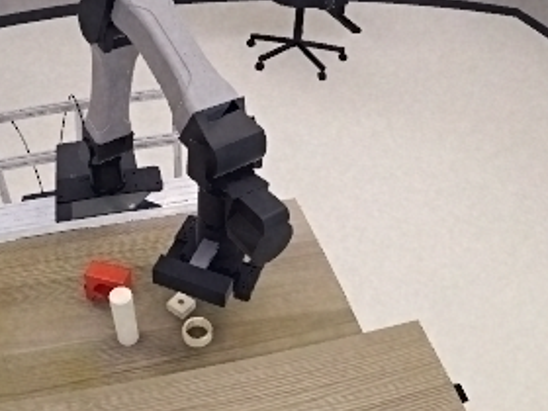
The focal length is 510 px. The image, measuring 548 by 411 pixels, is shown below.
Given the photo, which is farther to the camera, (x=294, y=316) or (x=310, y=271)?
(x=310, y=271)

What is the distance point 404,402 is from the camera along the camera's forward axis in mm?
485

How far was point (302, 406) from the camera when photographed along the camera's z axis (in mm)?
471

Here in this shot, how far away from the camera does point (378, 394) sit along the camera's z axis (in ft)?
1.605

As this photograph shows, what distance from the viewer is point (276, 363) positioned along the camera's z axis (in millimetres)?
506

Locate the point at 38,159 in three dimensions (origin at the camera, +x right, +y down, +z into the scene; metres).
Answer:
(-0.480, -0.104, 0.972)

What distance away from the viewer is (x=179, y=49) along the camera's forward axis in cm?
53.1

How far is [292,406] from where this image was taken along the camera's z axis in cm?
46.9

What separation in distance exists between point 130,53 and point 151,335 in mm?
388

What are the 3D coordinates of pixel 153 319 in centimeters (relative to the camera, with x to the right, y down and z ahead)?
(-16.8, 16.0, 68.9)

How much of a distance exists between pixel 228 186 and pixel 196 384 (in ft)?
0.686

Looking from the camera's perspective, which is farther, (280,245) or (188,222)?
(188,222)

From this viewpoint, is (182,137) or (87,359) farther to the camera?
(87,359)

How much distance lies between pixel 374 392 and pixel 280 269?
0.326 meters

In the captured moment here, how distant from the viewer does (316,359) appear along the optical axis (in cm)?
51.5

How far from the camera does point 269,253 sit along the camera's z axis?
0.555 meters

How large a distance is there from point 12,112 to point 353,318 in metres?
0.919
